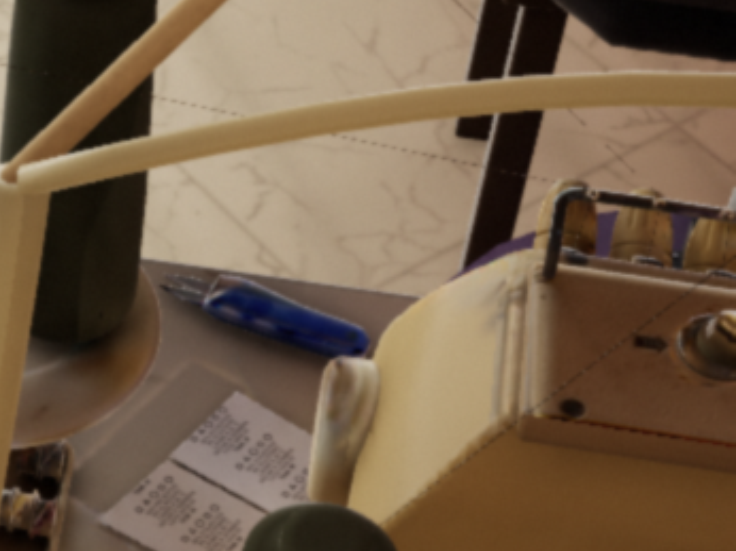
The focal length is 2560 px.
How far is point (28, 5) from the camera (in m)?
0.835
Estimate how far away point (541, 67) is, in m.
2.042
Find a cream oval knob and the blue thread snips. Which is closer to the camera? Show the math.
Cream oval knob: pixel (330, 460), depth ≈ 105.2 cm
Blue thread snips: pixel (292, 320), depth ≈ 124.1 cm
Depths: 105.2 < 124.1
Closer to the camera: cream oval knob
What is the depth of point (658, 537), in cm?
97.3
